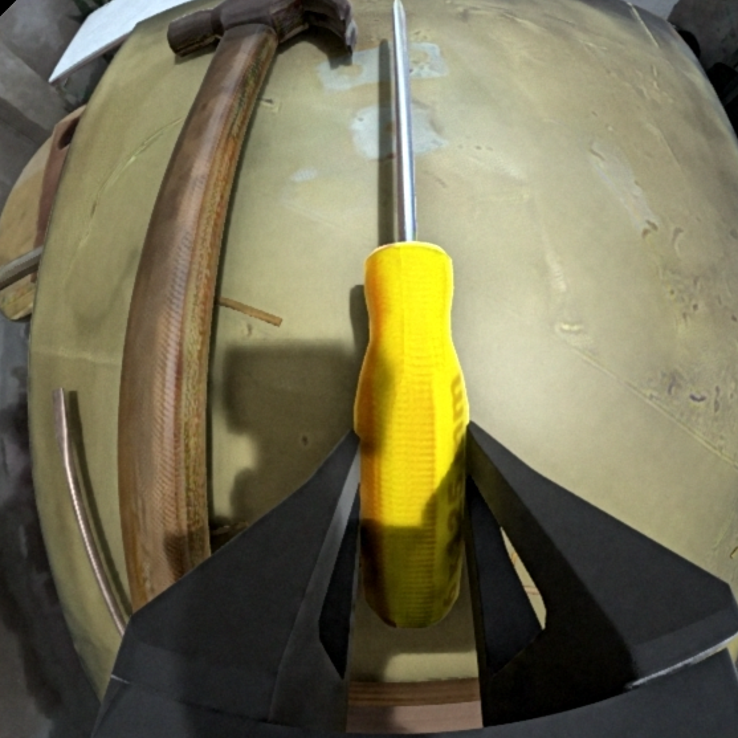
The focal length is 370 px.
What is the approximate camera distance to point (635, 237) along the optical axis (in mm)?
118

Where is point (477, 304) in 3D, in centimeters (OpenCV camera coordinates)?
(3.7, -2.2, 12.2)

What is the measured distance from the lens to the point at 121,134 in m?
0.144

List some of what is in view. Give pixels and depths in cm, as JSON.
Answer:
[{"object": "yellow handled screwdriver", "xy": [398, 531], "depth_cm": 8.0}]

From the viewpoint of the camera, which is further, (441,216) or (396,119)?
(441,216)

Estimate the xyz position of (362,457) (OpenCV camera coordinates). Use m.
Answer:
(-0.002, 0.021, 0.088)

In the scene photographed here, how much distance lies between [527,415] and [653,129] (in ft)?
0.539

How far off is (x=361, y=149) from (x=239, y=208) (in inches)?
2.10

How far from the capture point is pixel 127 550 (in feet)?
0.324

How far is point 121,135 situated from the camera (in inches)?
5.68

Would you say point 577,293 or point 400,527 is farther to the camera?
point 577,293

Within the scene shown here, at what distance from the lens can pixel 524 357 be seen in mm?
119

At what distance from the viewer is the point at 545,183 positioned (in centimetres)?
12.2

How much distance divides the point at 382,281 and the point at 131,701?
90 mm

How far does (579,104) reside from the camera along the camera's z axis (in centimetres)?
12.3

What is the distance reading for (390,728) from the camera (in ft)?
0.319

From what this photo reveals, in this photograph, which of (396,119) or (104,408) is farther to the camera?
(104,408)

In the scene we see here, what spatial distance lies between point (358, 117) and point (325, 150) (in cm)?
2.2
